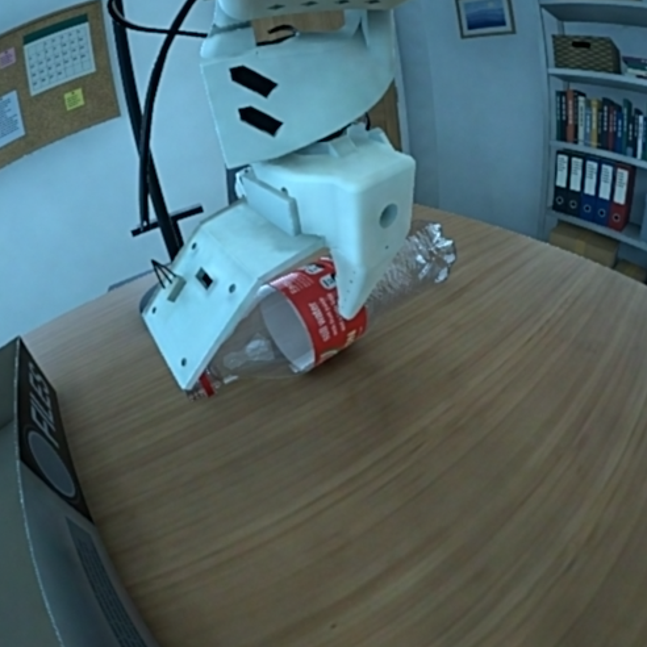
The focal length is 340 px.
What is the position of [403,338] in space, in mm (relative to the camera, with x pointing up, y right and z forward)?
(-11, 60, 249)

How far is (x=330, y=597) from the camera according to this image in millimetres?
110

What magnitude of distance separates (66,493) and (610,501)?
11.38 inches

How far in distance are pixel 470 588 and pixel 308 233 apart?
16.1cm

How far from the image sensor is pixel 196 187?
1.368m

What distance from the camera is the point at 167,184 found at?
50.72 inches

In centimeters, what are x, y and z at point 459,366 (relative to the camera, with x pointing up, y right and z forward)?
(-2.9, 9.2, 21.5)

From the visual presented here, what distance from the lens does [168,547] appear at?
0.435ft

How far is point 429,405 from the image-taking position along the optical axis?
192 mm

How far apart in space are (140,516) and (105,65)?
1.574m

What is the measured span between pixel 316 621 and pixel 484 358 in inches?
7.50

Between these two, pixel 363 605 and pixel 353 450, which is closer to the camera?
pixel 363 605

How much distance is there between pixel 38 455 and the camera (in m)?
0.127

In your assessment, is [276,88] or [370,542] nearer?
[276,88]

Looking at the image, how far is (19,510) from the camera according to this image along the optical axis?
0.138 metres

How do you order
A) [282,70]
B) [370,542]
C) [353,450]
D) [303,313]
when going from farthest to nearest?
[303,313], [353,450], [370,542], [282,70]

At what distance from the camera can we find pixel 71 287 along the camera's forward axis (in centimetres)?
120.9

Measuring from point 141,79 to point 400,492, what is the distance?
1.605 meters

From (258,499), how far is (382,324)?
16.4 centimetres

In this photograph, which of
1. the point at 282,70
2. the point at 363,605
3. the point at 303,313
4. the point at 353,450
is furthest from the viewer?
the point at 303,313

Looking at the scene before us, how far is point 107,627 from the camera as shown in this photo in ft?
0.226

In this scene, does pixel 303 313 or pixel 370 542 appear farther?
pixel 303 313

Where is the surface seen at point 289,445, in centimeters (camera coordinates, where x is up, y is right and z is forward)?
(-6.9, -1.9, 18.3)
